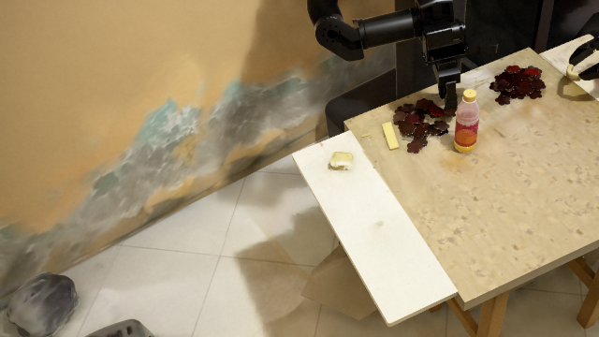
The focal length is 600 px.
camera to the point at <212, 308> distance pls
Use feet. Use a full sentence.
Looking through the camera, the point at <212, 308> is about 6.6 ft away.
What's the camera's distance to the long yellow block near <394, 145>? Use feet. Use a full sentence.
From the look of it, the long yellow block near <394, 145> is 5.2 ft from the camera.
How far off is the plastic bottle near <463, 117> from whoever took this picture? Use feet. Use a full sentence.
The scene depth at the plastic bottle near <463, 117> is 4.7 ft.
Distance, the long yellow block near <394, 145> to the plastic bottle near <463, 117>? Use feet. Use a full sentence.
The 3D distance between the long yellow block near <394, 145> and the plastic bottle near <463, 117> comes to 0.7 ft.
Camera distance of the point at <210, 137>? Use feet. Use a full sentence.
The picture puts the point at <210, 137> at a depth of 7.1 ft.
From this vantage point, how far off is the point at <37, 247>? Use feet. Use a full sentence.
In camera coordinates, the point at <37, 247> has a depth of 6.9 ft.
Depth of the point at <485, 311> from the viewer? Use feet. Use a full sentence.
In this image, the depth of the point at <485, 311> is roughly 4.8 ft.
